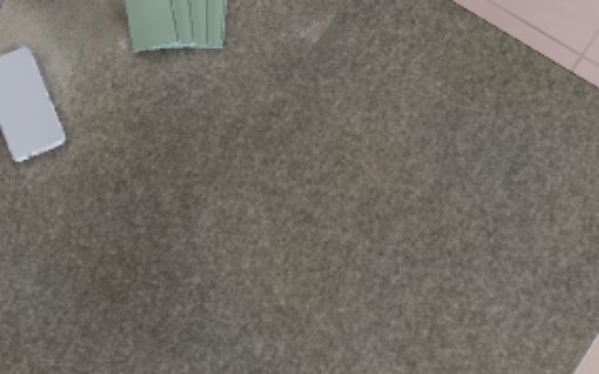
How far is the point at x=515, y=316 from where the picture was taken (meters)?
1.52 meters.
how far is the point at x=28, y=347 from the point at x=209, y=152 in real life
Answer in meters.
0.34 meters.
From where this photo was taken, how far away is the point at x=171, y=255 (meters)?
1.54 meters.
